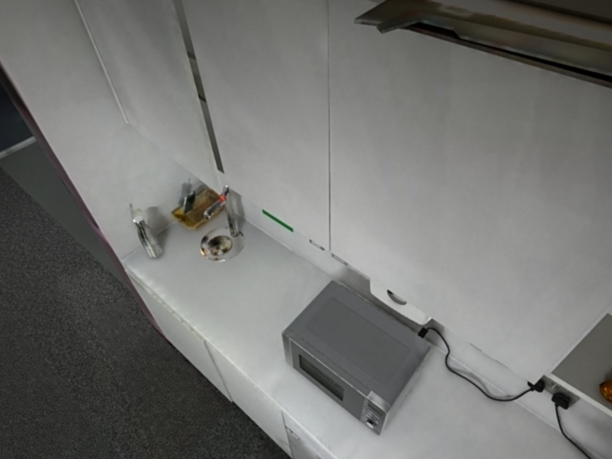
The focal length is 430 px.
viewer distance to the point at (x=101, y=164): 1.76m
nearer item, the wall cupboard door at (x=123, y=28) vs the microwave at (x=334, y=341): The wall cupboard door
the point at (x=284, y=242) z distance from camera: 2.10m
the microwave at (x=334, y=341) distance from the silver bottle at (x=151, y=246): 1.03m
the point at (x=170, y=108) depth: 1.32m
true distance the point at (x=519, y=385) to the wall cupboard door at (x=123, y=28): 1.73m
